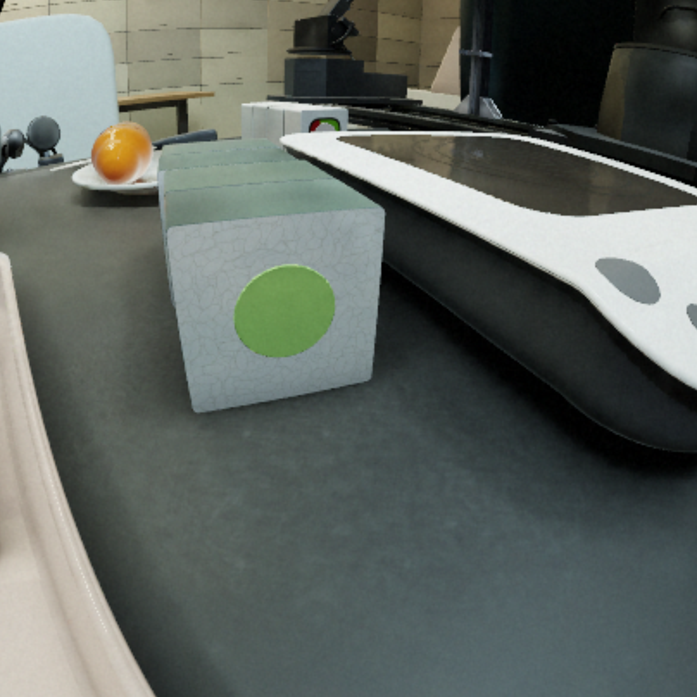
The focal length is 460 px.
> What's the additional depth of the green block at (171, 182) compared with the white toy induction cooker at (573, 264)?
0.8 in.
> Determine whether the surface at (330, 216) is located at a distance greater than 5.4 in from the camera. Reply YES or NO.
NO.
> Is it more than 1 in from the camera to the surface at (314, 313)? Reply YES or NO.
YES.
